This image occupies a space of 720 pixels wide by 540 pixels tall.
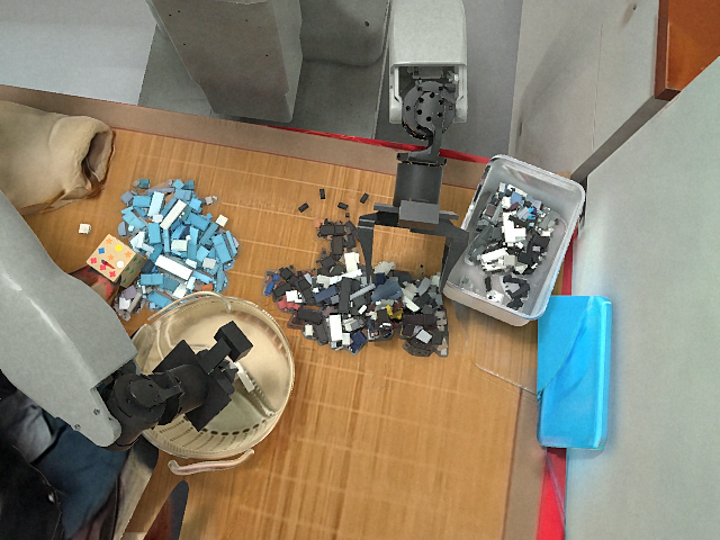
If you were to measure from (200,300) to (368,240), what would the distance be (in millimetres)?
302

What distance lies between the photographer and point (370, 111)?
1239mm

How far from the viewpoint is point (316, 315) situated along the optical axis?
92.4cm

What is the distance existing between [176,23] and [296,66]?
30.8 centimetres

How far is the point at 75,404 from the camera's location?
596mm

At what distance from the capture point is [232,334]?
725mm

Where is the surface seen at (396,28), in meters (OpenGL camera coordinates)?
(0.044, 0.290, -0.707)

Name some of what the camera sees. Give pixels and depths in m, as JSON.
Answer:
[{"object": "blue rectangular slab", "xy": [576, 376], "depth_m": 0.824}, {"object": "patterned beige cube", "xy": [125, 255], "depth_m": 0.900}, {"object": "plastic container", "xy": [524, 177], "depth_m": 0.885}]

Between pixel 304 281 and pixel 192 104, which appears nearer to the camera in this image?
pixel 304 281

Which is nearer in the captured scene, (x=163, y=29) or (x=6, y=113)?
(x=6, y=113)

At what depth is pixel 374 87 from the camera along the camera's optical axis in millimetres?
1250

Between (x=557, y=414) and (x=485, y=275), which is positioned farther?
(x=485, y=275)

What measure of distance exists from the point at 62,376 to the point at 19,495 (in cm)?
19.1

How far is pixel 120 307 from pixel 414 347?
46.6 cm

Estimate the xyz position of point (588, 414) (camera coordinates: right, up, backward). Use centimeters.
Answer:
(30.5, -19.2, -78.2)

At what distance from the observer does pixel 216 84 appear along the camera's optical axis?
1079 millimetres

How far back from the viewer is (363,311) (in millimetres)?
912

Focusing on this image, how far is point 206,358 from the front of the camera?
72.9 centimetres
